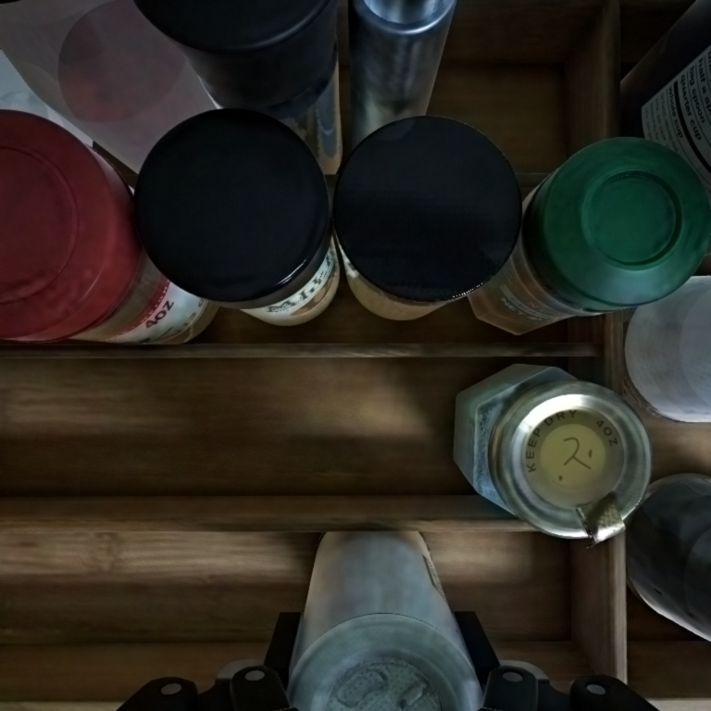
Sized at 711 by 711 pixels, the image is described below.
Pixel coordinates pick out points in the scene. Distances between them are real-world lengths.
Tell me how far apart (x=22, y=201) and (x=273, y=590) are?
0.185m

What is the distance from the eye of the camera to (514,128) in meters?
0.255

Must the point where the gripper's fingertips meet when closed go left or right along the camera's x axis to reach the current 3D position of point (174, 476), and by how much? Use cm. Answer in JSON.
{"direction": "left", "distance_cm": 8.5}

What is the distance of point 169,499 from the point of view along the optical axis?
0.250m

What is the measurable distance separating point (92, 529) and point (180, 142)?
147 mm

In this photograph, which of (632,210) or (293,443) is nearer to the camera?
(632,210)

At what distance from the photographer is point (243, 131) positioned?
5.74 inches

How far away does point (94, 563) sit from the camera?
0.838 feet

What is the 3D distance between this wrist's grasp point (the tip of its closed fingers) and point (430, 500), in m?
0.067

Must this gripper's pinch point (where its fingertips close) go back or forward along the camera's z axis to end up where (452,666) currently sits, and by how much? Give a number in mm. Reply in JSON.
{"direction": "back", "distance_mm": 47}

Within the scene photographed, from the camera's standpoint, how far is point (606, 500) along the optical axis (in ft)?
0.581

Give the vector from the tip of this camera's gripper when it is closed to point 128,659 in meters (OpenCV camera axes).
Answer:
(-0.100, 0.032, 0.050)

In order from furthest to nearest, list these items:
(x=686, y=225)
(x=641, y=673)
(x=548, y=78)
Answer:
1. (x=548, y=78)
2. (x=641, y=673)
3. (x=686, y=225)

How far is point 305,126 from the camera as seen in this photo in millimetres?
183

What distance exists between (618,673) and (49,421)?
24.6 centimetres

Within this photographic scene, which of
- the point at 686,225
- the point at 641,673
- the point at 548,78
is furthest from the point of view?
the point at 548,78

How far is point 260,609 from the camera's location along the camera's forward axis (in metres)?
0.255

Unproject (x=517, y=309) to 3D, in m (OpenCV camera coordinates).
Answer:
(0.055, -0.015, 0.198)

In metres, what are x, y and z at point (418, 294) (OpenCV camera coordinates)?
(0.016, -0.016, 0.152)

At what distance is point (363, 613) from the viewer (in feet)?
0.494

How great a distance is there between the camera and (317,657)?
0.475 feet

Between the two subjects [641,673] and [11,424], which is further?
[11,424]

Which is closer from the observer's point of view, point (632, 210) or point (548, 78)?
point (632, 210)

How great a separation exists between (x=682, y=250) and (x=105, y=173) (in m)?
0.138

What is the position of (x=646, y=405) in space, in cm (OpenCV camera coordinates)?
(12.2, 2.1, 24.8)

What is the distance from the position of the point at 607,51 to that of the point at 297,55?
0.135 meters

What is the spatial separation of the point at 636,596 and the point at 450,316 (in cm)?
14.4
